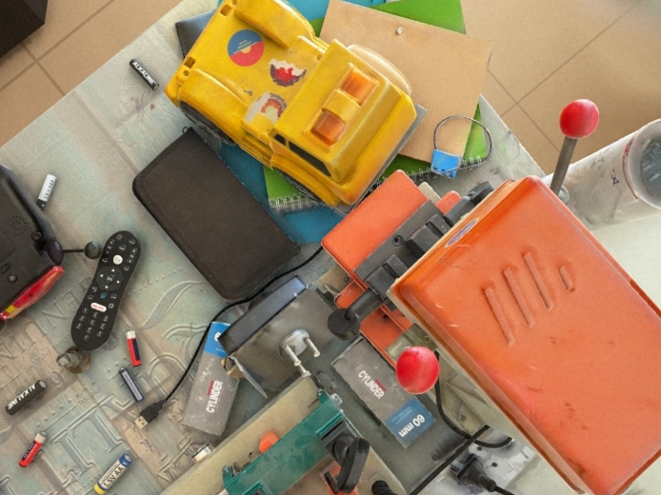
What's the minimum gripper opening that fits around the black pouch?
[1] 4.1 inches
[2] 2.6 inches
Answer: 1
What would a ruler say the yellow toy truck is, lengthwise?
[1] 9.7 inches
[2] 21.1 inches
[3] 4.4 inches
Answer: 1
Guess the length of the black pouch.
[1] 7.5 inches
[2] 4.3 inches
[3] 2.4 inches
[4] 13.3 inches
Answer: 1
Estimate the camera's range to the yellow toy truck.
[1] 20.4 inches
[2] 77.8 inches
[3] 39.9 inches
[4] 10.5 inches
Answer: 1
